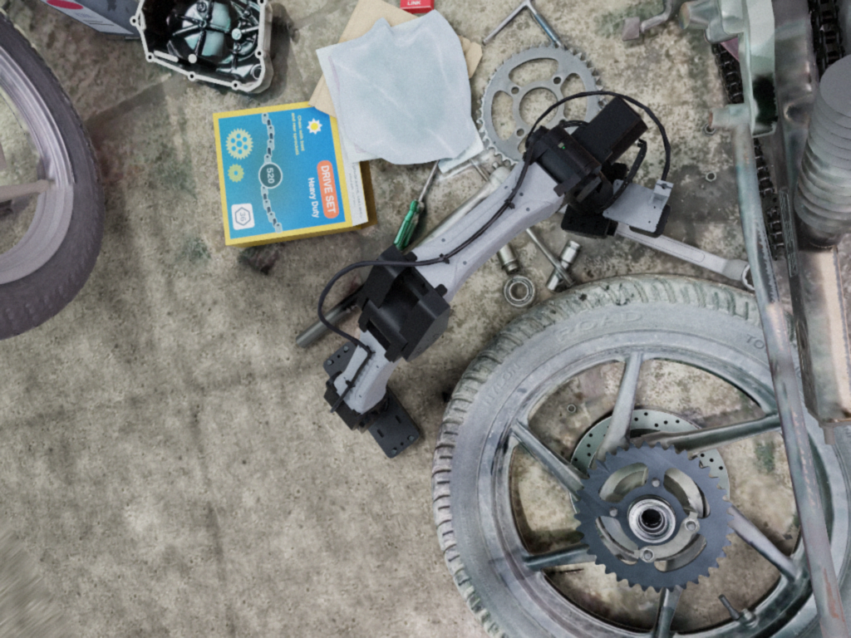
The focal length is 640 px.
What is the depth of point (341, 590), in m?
1.120
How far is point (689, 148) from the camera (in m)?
0.943
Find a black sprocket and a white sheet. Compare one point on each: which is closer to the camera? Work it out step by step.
Black sprocket: at (587, 506), depth ≈ 84.1 cm
White sheet: at (422, 64), depth ≈ 101.5 cm
Compare the depths: 84.1 < 101.5
Answer: black sprocket
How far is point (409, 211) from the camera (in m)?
1.050
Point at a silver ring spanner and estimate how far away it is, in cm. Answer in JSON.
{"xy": [732, 266], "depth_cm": 90.9}
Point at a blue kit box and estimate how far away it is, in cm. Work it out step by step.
Location: (258, 159)
Edge pixels: (219, 181), (368, 162)
Size in the image = sqrt((368 - 219)^2 + (181 - 162)^2) = 150 px
Real size ≈ 26.1 cm
Depth = focal length * real size / size in the image = 640 * 26.1 / 150 = 111.4 cm
